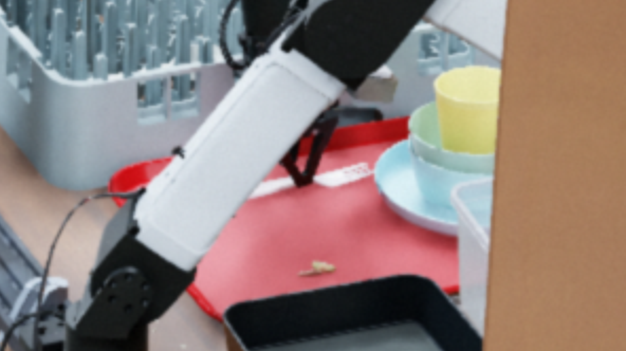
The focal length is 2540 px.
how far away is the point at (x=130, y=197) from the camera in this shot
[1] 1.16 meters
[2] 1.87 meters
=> 2
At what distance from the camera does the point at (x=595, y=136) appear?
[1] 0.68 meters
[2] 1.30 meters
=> 2
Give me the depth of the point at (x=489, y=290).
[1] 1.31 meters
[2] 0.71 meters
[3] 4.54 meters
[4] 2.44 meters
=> 1
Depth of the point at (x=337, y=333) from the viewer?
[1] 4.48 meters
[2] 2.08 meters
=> 2
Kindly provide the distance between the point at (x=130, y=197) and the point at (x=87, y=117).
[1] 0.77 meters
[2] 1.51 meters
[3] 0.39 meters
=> 3
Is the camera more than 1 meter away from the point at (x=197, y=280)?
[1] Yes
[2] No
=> 1
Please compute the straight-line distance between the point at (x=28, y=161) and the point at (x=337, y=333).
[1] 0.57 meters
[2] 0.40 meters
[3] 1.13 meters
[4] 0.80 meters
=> 2
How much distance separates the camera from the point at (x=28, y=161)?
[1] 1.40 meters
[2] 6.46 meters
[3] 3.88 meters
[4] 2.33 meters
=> 4
